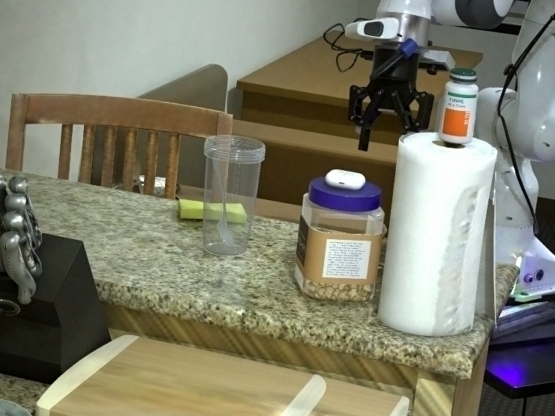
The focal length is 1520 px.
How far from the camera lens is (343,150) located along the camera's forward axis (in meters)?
4.408

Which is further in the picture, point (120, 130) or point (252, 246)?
point (120, 130)

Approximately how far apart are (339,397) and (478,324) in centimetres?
26.3

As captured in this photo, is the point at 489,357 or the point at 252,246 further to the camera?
the point at 489,357

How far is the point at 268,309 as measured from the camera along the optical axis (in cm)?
231.5

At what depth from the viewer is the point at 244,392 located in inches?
87.60

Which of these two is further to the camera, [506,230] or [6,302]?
[506,230]

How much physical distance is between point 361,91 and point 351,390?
50.8cm

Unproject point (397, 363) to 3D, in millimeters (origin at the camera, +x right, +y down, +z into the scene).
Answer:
(177, 230, 2248)

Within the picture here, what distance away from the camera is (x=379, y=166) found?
435.8 centimetres

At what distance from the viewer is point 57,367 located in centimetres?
221.7

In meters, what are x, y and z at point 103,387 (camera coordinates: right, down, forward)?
(-0.251, 0.258, 2.190)

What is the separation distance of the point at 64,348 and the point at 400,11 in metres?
0.753

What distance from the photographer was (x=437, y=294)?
2.254 m

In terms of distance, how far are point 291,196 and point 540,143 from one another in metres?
1.692

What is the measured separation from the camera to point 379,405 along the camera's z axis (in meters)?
2.229

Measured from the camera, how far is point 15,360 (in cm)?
223.6
